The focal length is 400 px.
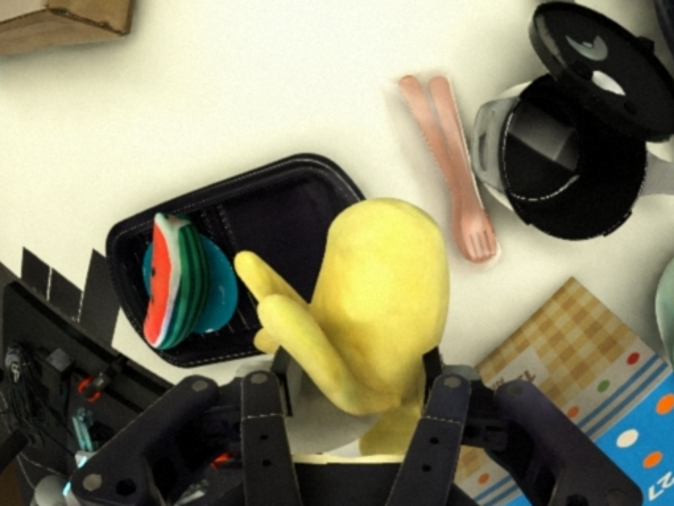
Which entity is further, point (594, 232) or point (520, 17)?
point (520, 17)

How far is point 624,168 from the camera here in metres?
0.238

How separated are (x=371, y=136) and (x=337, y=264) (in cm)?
19.6

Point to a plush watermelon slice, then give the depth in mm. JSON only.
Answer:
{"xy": [176, 309], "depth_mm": 312}

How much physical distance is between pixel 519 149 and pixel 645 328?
25.6 centimetres

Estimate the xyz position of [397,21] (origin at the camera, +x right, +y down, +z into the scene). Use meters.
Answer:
(0.044, -0.179, 0.275)

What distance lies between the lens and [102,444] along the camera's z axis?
0.528m

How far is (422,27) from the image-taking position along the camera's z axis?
0.274 meters

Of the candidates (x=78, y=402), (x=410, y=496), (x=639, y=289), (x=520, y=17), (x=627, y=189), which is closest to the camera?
(x=410, y=496)

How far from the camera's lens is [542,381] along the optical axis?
0.909 feet

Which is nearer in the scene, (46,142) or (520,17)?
(520,17)

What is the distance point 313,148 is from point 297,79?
5.7cm

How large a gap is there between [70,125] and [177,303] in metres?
0.212

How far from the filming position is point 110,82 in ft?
1.021

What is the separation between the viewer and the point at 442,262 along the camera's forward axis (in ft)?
0.429

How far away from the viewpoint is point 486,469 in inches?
10.29

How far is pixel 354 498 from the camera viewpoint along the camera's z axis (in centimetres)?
8.1

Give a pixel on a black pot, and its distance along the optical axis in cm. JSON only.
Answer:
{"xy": [538, 181], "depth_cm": 30.2}

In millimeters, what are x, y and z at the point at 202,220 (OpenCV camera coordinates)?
(-118, -26, 340)
